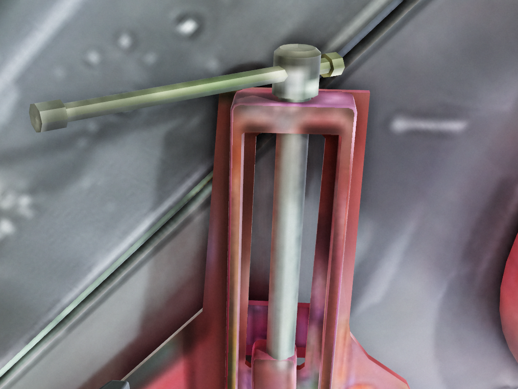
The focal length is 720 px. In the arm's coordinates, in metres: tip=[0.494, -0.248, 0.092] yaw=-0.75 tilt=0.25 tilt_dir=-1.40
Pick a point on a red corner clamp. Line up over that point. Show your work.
Red corner clamp: at (341, 120)
Going straight down, the gripper lands at: (246, 218)
Error right in the picture ≈ 0.018 m
Error up in the picture ≈ 0.028 m
Picture right, in the arm's axes = (cos(yaw), sin(yaw)) = (cos(-0.75), sin(-0.75)) = (0.732, -0.682)
Picture up, in the arm's axes = (-sin(yaw), cos(yaw)) = (0.682, 0.732)
Move = error right × picture right + error up × picture up = 0.018 × (0.732, -0.682) + 0.028 × (0.682, 0.732) = (0.032, 0.008) m
New position = tip + move = (0.494, -0.248) + (0.032, 0.008) = (0.526, -0.240) m
Distance to move = √(0.032² + 0.008²) = 0.033 m
Lined up before the move (within 0.02 m)? 0.033 ≥ 0.02, so no
